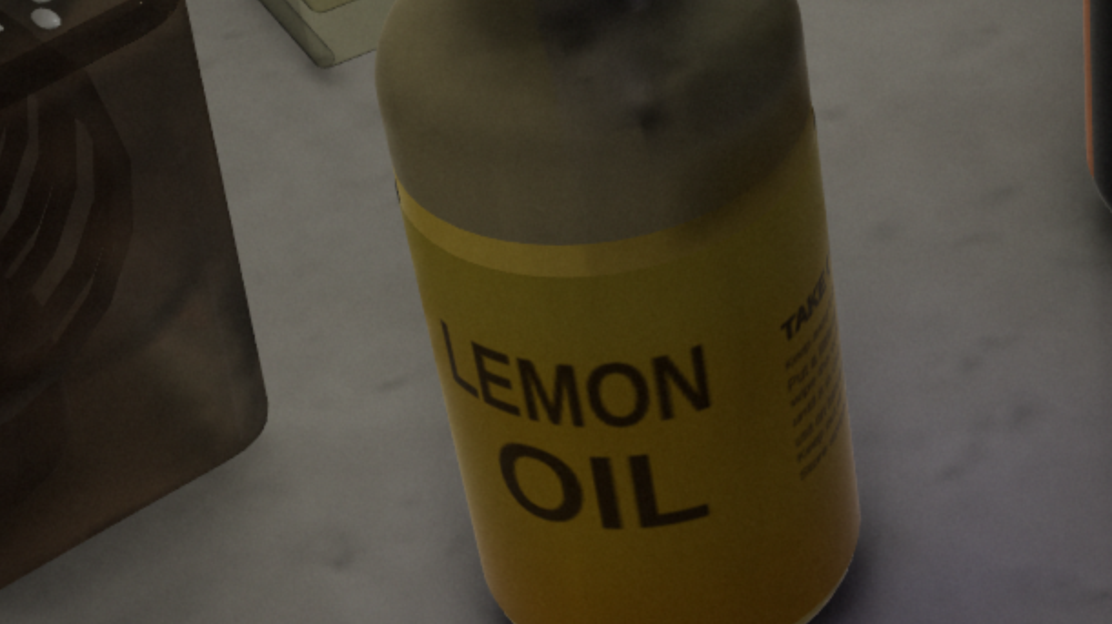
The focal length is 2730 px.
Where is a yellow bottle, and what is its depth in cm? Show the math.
Position in the image: (661, 499)
Opposite edges: (429, 337), (831, 266)
Size in the image = sqrt((831 - 429)**2 + (337 - 266)**2) = 408 px
Real size ~ 4.5 cm
Depth = focal length * real size / size in the image = 2730 * 4.5 / 408 = 30.1 cm
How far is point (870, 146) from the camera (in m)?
0.403
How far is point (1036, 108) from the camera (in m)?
0.404
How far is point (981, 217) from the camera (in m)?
0.385
